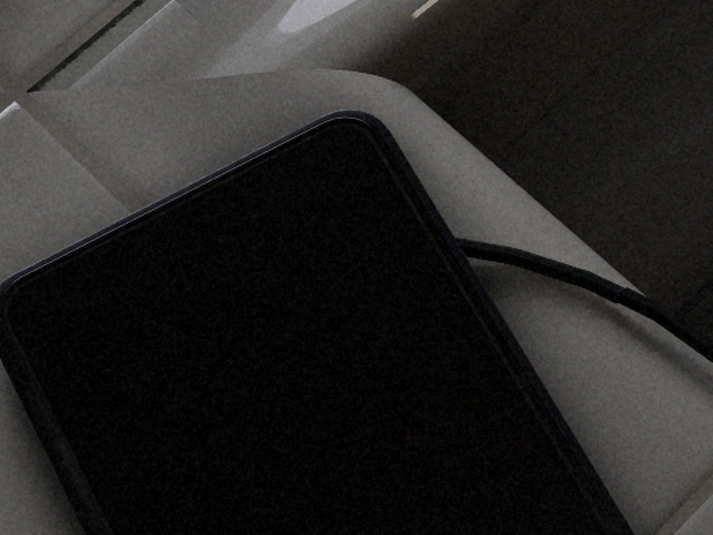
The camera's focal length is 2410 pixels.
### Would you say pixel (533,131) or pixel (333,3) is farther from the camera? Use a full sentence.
From the camera's viewpoint, the farther of pixel (533,131) and pixel (333,3) is pixel (533,131).

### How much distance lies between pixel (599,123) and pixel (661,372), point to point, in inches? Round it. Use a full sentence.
The distance separating pixel (599,123) and pixel (661,372) is roughly 7 in.

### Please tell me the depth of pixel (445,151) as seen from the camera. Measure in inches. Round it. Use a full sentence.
The distance between the camera and pixel (445,151) comes out to 18 in.

